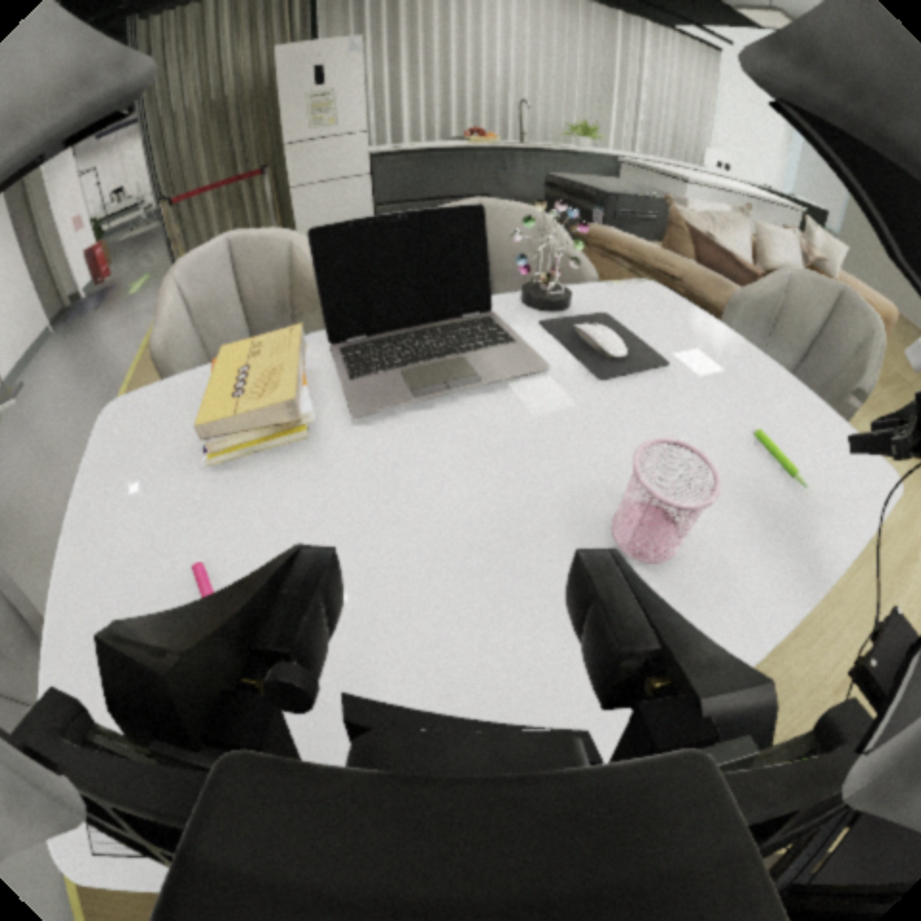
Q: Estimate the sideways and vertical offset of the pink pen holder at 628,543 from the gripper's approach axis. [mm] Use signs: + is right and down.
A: [168, 128]
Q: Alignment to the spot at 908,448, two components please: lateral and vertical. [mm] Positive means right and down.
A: [393, -10]
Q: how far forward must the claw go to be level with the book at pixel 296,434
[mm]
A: 397
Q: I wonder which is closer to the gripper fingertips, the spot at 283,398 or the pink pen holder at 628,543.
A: pink pen holder
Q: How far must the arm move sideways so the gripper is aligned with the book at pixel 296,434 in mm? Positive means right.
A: -201
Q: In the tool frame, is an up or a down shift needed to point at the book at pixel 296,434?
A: down
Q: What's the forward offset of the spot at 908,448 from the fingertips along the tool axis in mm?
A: 111
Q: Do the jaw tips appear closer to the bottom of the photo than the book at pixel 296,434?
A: yes
